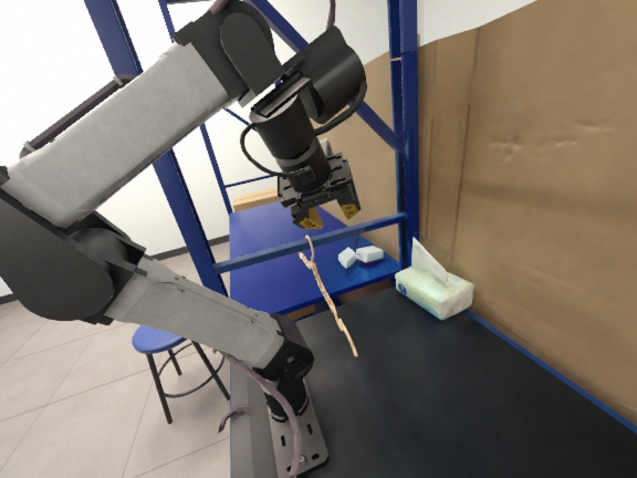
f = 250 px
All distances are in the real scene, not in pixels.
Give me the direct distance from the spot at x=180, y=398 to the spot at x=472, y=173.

The vector from the spot at x=180, y=398 to the spot at x=472, y=173 has a length of 1.597 m.

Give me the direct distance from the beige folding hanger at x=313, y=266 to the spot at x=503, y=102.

The vector from the beige folding hanger at x=313, y=266 to the spot at x=503, y=102 has a length of 0.458 m.

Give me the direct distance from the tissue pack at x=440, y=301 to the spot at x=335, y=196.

The vector from the tissue pack at x=440, y=301 to the spot at x=335, y=196 has a length of 0.342 m.

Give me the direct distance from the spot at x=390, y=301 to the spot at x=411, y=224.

The vector from the spot at x=390, y=301 to the spot at x=411, y=224 has a length of 0.193 m.

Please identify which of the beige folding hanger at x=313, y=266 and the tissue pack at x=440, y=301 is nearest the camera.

Comparing the beige folding hanger at x=313, y=266 with the tissue pack at x=440, y=301, the nearer to the camera is the tissue pack.

